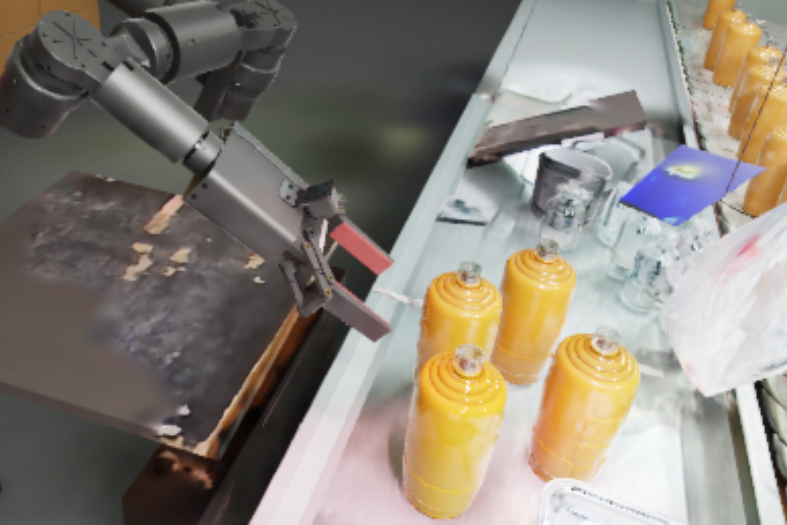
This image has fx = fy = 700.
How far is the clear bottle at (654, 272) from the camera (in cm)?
102.9
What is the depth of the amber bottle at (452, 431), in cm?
64.7
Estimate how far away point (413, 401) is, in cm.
66.4
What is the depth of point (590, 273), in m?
1.108
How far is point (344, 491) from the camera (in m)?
0.720
